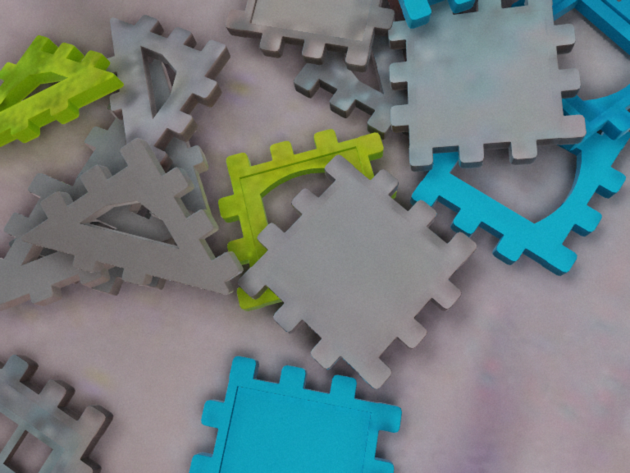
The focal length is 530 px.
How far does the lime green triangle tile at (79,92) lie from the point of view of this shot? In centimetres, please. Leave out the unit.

16.6

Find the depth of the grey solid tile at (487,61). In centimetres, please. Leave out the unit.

15.7

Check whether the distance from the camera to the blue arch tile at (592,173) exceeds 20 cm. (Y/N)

N

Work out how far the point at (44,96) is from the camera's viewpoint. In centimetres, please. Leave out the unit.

17.1

